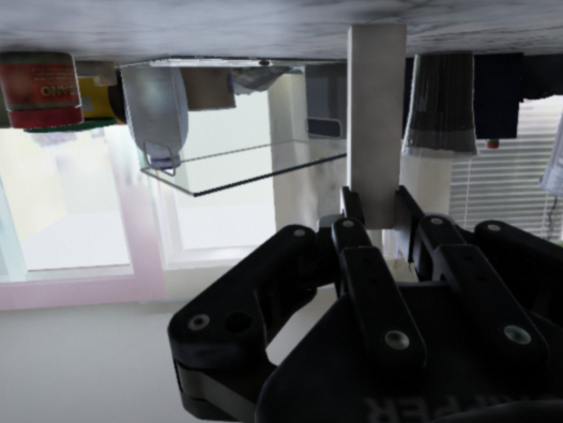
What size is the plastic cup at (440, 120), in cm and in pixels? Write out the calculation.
Physical size ≈ 12.1 cm
Edge pixels: (440, 51), (440, 160)
Apparent size = 160 − 51 = 109 px
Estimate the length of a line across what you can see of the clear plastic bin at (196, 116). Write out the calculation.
Physical size ≈ 12.7 cm
Edge pixels: (233, 54), (233, 187)
Apparent size = 187 − 54 = 133 px
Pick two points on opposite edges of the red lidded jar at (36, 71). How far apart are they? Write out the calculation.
Physical size ≈ 4.0 cm
Edge pixels: (35, 50), (39, 110)
Apparent size = √((39 − 35)² + (110 − 50)²) = 60 px
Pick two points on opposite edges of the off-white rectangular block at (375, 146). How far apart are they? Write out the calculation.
Physical size ≈ 9.4 cm
Edge pixels: (375, 230), (377, 23)
Apparent size = √((377 − 375)² + (230 − 23)²) = 207 px
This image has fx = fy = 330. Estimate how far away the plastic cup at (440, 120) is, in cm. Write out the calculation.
Distance = focal length × physical size / apparent size = 330 × 12.1 / 109 = 36.6 cm
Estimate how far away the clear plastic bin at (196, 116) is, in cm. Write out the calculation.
Distance = focal length × physical size / apparent size = 330 × 12.7 / 133 = 31.5 cm
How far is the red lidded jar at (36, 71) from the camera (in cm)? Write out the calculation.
Distance = focal length × physical size / apparent size = 330 × 4.0 / 60 = 22.0 cm
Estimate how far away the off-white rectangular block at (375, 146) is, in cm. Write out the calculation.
Distance = focal length × physical size / apparent size = 330 × 9.4 / 207 = 15.0 cm
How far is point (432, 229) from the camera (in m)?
0.120
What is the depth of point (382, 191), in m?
0.159
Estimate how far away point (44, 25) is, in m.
0.142
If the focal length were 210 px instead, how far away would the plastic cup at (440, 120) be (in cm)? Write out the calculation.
Distance = focal length × physical size / apparent size = 210 × 12.1 / 109 = 23.3 cm
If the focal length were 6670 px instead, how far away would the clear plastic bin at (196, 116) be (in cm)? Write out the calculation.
Distance = focal length × physical size / apparent size = 6670 × 12.7 / 133 = 636.9 cm
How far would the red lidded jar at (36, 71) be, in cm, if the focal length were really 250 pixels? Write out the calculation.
Distance = focal length × physical size / apparent size = 250 × 4.0 / 60 = 16.7 cm
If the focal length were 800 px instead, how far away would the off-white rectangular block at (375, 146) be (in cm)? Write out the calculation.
Distance = focal length × physical size / apparent size = 800 × 9.4 / 207 = 36.3 cm
